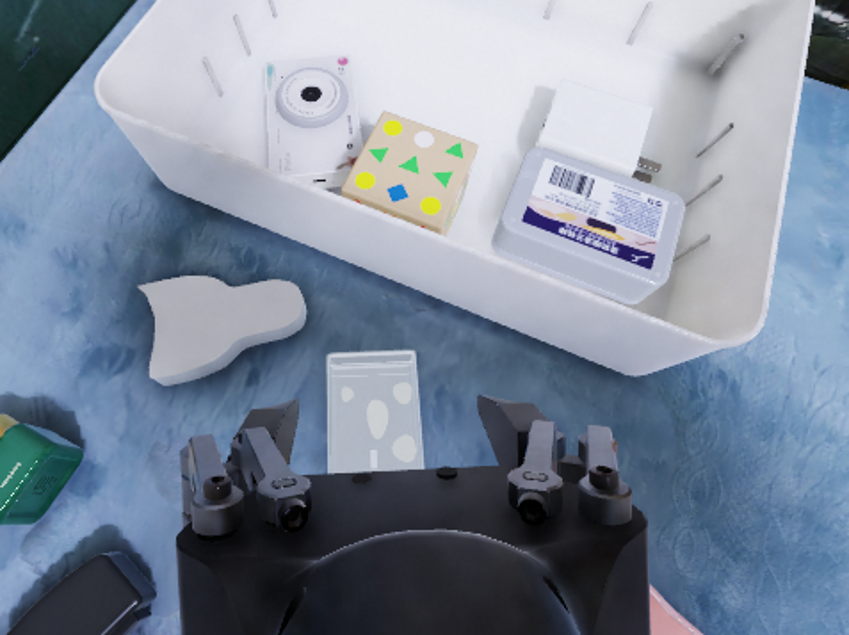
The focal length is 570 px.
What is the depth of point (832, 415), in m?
0.301
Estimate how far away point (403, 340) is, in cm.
31.8
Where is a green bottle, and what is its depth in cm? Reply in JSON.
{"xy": [31, 484], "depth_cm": 26.0}
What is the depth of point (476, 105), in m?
0.384
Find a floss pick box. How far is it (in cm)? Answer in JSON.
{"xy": [556, 230], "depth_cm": 30.7}
